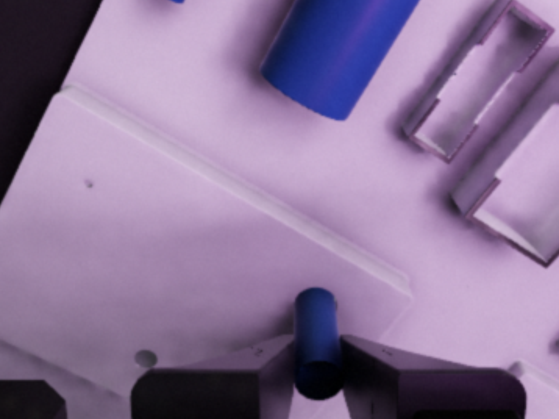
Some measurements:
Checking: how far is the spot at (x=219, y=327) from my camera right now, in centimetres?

22.4 centimetres

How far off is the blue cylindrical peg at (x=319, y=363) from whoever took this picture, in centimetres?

17.7 centimetres

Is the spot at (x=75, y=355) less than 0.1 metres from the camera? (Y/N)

N

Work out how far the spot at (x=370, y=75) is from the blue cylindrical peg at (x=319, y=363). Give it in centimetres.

9.1 centimetres

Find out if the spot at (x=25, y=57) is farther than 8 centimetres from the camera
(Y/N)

Y

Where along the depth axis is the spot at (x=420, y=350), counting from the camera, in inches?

9.6 inches

